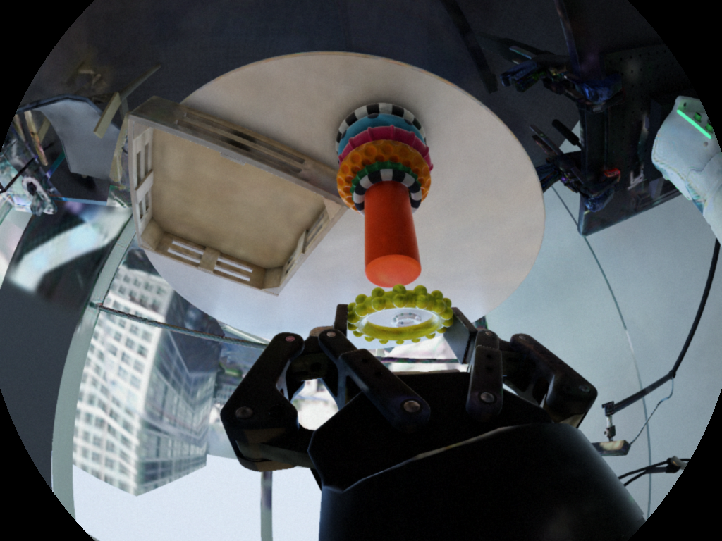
What is the depth value of the wooden tray at (x=283, y=187)? Use centimetres. Tell me briefly. Answer: 34.1 centimeters, roughly.
So how far away from us is the orange ring at (x=411, y=158) in this picture? Use centimetres. Answer in a sentence. Answer: The depth is 20.4 centimeters.
How far is the wooden tray at (x=283, y=187) away from the orange stacking post at (x=400, y=245)? Use centimetres. Tell me briefly. Answer: About 24.1 centimeters.
whats closer to the camera the lime green bumpy ring at (x=424, y=301) or the orange stacking post at (x=400, y=245)
Answer in a sentence. Answer: The lime green bumpy ring is closest.
Which is at a greater distance from the camera, pixel (x=371, y=493) or pixel (x=295, y=201)? Tell me briefly. Answer: Probably pixel (x=295, y=201).
depth of pixel (x=295, y=87)
Use centimetres. Tell me briefly. Answer: Roughly 22.9 centimeters.
What depth would a depth sensor at the camera report for pixel (x=567, y=184)? Use centimetres. Tell me briefly. Answer: 39.6 centimeters or so.
When you look at this photo, can you tell me which of the two, pixel (x=436, y=265) or pixel (x=243, y=403), is positioned farther away from the camera that took it? Tell me briefly. Answer: Pixel (x=436, y=265).
